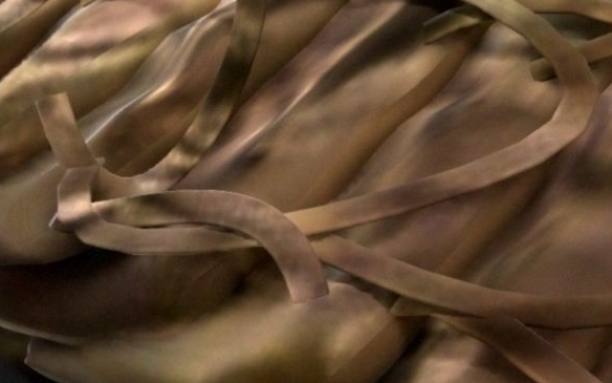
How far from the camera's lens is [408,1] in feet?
2.03

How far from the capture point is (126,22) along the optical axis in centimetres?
62.1

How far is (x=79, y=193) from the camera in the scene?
515 mm

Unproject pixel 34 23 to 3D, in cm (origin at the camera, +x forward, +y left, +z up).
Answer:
(66.0, 16.2, 10.0)

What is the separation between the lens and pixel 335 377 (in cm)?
45.2

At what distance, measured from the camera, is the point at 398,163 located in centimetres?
53.7

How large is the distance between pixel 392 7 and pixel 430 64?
1.93 inches

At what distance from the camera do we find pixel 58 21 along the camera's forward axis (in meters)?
0.68

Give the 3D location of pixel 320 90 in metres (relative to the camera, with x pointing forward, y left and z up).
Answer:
(0.568, -0.007, 0.050)

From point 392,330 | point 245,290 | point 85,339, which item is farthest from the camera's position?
point 85,339

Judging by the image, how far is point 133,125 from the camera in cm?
55.3

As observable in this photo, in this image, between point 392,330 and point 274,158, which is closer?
point 392,330

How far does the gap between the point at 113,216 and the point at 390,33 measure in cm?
18.9

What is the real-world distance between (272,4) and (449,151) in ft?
0.50

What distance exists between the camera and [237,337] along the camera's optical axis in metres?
0.50

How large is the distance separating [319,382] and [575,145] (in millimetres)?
186

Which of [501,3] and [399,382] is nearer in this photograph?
[399,382]

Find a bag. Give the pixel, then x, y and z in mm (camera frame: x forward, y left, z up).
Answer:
(217, 362), at (496, 39, -75)
